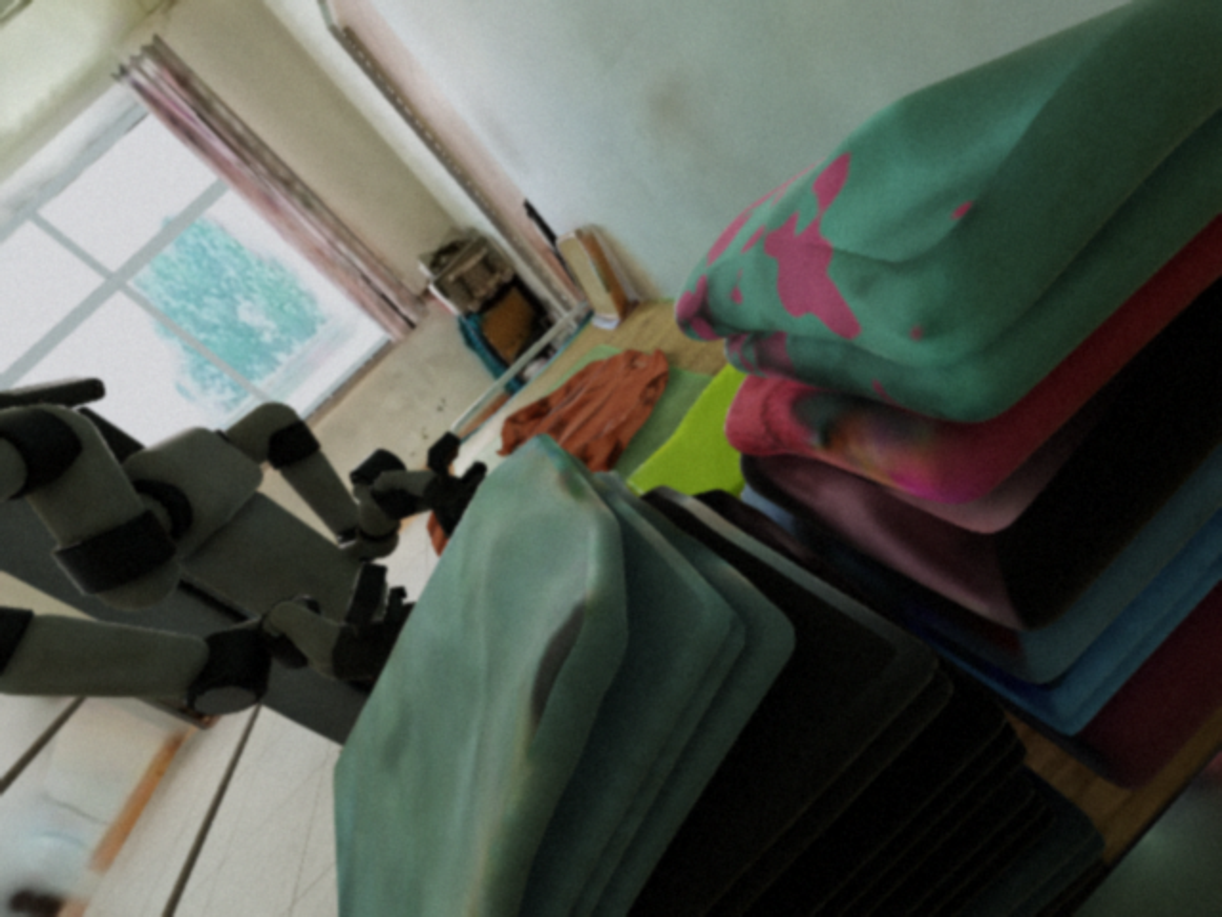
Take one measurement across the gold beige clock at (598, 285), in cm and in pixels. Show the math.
Actual size ~ 29.8 cm
Edges: (570, 231), (616, 318)
Size in pixels = sqrt((616 - 570)**2 + (318 - 231)**2) = 98 px
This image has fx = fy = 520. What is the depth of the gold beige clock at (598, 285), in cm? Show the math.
Depth = focal length * actual size / size in pixels = 520 * 29.8 / 98 = 158.1 cm
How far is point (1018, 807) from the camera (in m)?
0.226
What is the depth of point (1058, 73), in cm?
17.1
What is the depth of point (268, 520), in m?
0.800
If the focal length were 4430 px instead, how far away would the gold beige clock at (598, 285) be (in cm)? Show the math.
Depth = focal length * actual size / size in pixels = 4430 * 29.8 / 98 = 1347.1 cm
